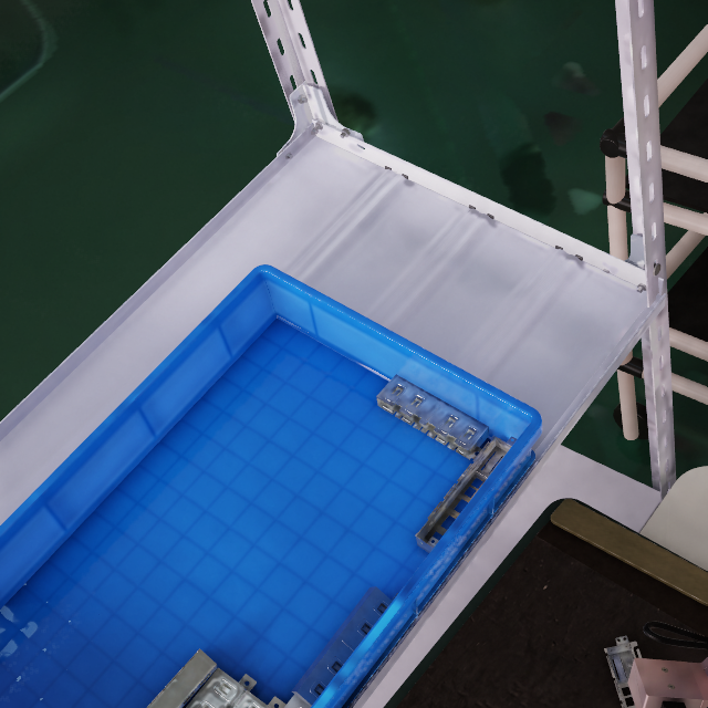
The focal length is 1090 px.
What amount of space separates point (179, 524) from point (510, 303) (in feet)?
1.356

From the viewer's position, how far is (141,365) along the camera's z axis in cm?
118.1

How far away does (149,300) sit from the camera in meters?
1.233

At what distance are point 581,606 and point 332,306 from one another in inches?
17.93

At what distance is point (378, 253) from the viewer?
4.026 ft

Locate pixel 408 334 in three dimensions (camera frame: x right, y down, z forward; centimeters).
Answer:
(5.8, -2.0, 115.6)

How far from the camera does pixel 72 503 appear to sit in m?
1.052

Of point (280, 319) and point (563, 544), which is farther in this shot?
point (563, 544)

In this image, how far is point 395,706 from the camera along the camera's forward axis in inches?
47.82

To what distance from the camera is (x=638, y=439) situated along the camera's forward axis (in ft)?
7.053

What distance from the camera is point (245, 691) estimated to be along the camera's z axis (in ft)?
3.108

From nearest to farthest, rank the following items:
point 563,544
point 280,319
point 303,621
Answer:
point 303,621
point 280,319
point 563,544

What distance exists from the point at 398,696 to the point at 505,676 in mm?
121

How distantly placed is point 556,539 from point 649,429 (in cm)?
19.6

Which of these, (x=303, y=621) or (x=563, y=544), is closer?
(x=303, y=621)

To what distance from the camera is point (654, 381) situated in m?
1.225

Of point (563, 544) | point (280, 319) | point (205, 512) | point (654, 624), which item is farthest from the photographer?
point (563, 544)

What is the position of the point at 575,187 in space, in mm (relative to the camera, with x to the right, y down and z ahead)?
(537, -403, 2650)

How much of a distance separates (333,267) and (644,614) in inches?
20.35

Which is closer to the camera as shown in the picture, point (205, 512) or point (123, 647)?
point (123, 647)

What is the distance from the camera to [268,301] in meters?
1.167

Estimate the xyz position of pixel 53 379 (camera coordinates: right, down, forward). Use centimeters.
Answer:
(-32.1, 2.8, 117.0)

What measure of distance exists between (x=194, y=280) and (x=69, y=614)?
404mm
